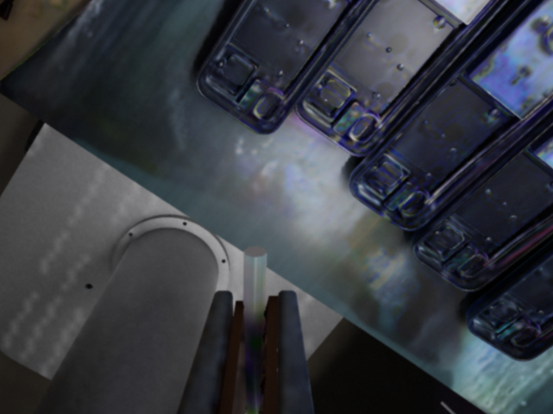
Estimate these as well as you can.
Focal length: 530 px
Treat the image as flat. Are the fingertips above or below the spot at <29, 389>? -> above
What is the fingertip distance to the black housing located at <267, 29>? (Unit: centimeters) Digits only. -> 29.4
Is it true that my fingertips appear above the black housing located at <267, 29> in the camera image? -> no
